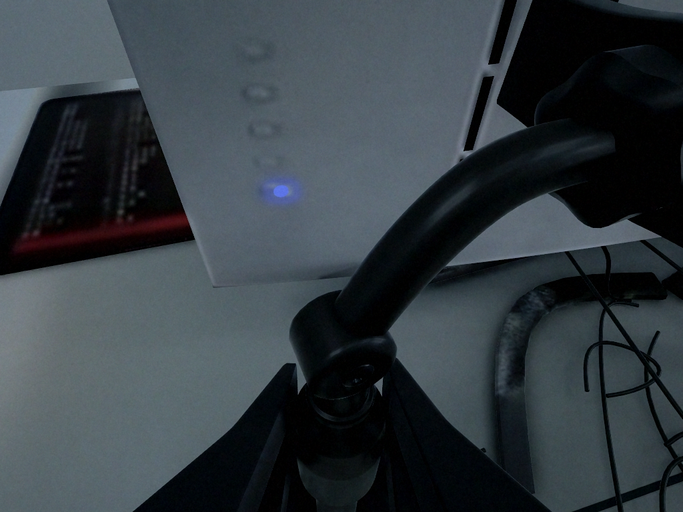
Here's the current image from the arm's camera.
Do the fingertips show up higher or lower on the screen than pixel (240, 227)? lower
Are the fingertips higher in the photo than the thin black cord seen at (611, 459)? yes
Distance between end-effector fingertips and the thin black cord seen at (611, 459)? 20.4 centimetres
